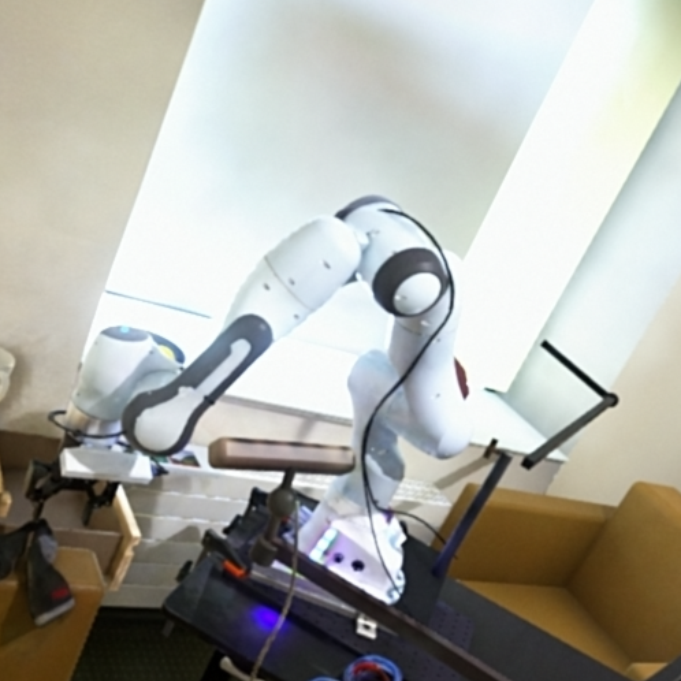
Q: How far is it from the point at (209,479) over to the point at (70,166)? Give it in centimeters.
A: 81
Q: the depth at the point at (420,479)? Give it in centimeters.
A: 258
Q: Camera distance of the point at (245,460)? Give it in centimeters.
A: 86
Q: Compute the depth of the point at (205,517) in camera coordinates. Give it in centimeters.
A: 212
Q: Camera distance of the point at (77,172)? Give it in centimeters.
A: 173
Q: is the camera less than 130 cm away from the point at (70,166)
Return a boolean.
A: False
Q: Checking: how far is the point at (49,557) from my camera right now? Give it in centimeters.
A: 136
Q: Looking at this photo, what's the depth of the point at (209,479)? Give it in centimeters.
A: 207
